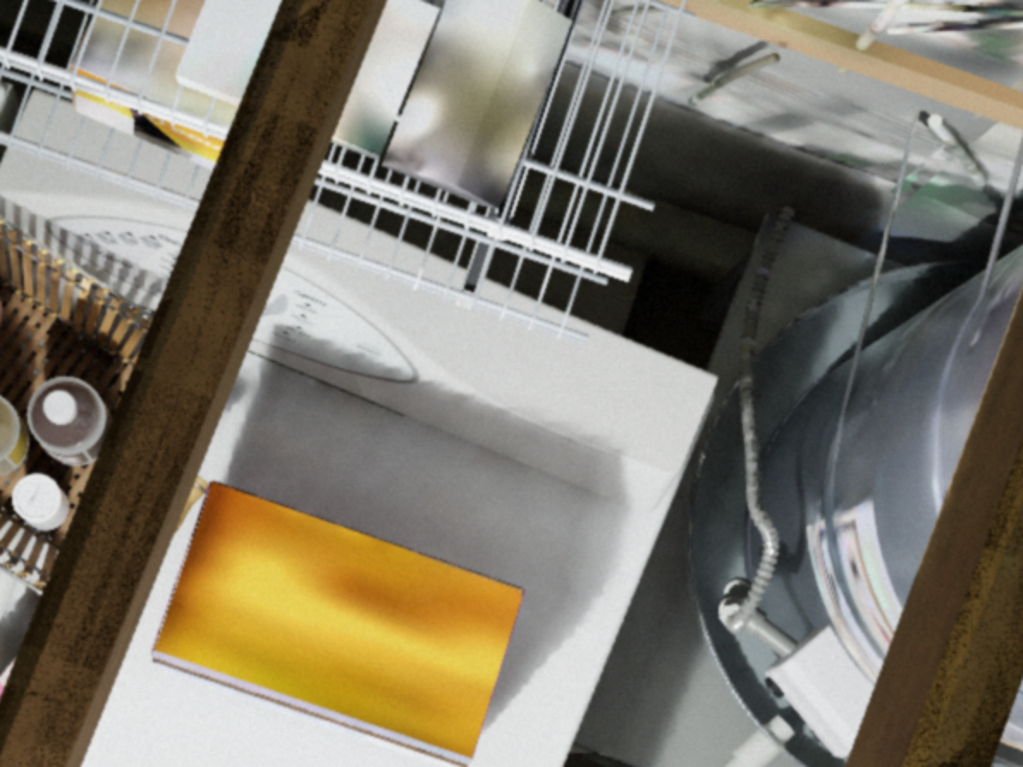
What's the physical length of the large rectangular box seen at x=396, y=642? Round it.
1 ft
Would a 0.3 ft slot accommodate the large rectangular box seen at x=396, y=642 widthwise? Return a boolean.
false
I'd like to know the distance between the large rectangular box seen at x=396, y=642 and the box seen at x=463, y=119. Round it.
2 ft
